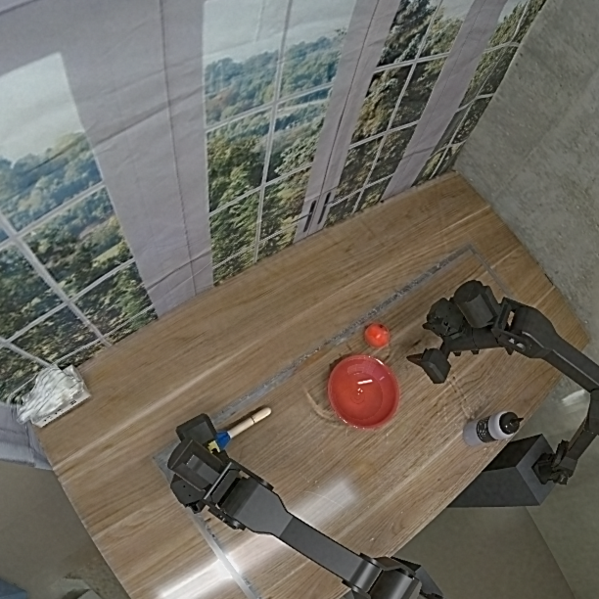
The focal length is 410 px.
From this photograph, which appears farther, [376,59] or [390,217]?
[390,217]

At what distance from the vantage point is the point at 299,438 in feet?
2.720

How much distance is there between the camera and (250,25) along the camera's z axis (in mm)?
409

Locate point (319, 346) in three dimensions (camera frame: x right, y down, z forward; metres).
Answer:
(0.046, 0.109, 0.933)

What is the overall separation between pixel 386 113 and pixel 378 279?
42.7cm

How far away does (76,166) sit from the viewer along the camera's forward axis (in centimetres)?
40.9

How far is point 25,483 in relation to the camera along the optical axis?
1348 mm

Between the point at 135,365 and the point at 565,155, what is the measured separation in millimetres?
1271

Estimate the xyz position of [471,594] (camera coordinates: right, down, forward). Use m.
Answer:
(0.841, 1.354, 1.452)

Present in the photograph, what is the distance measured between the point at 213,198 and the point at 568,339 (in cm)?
112.0

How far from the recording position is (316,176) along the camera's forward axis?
2.744ft

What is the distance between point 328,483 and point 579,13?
133.7 cm

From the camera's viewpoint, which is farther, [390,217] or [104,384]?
[390,217]

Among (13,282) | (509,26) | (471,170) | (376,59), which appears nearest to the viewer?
(13,282)

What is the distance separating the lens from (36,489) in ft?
4.425

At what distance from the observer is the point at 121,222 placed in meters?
0.545

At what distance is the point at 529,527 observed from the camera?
64.84 inches
